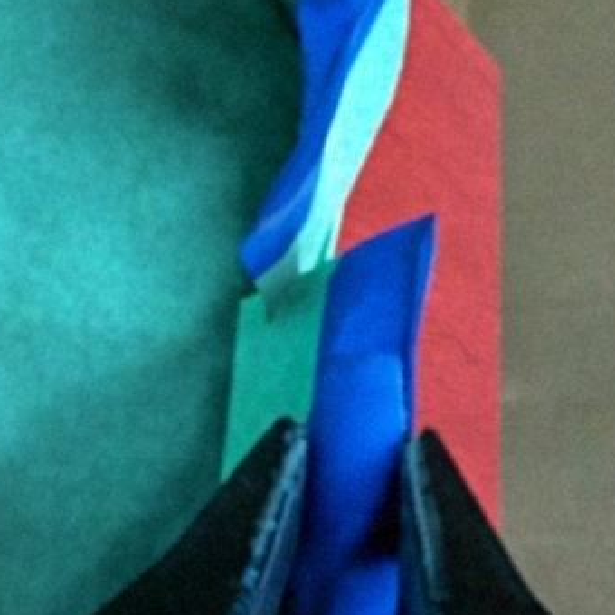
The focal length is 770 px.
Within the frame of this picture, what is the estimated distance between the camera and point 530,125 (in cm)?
57.3

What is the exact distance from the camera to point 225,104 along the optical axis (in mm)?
237

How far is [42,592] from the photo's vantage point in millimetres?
182

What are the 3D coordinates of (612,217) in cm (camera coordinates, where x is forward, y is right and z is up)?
(51.4, 21.3, 6.3)

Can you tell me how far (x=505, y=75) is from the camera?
599 millimetres

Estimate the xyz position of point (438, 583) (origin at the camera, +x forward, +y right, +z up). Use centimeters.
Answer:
(6.4, 1.1, -2.1)

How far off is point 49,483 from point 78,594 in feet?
0.085

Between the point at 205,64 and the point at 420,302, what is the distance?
0.493ft

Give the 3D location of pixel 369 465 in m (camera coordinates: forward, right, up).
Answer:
(0.090, 0.007, -0.017)

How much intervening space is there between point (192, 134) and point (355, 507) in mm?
161

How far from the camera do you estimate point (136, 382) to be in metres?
0.205

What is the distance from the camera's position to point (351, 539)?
0.284ft

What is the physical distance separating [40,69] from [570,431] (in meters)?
0.414

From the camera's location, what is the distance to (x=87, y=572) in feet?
0.629

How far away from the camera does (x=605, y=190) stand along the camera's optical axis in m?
0.522

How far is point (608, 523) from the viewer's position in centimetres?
47.2
